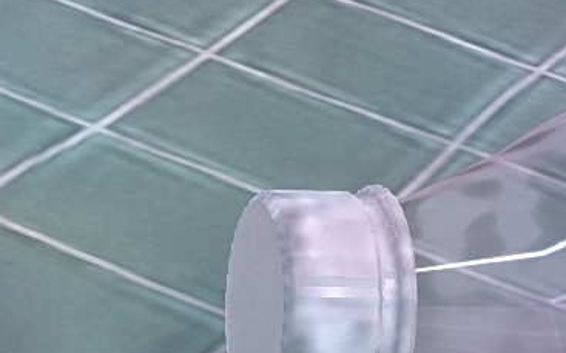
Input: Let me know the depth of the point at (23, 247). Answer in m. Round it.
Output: 0.47 m.
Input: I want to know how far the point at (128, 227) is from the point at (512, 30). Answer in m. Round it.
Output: 0.12 m.
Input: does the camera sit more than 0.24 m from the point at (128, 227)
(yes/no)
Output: Yes.
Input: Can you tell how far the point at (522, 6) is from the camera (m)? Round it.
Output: 0.58 m.
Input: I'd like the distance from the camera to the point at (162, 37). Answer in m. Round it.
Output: 0.54 m.
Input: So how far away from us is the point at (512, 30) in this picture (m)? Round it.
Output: 0.57 m.
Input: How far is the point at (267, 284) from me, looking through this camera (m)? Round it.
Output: 0.40 m.
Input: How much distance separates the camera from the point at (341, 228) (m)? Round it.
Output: 0.39 m.
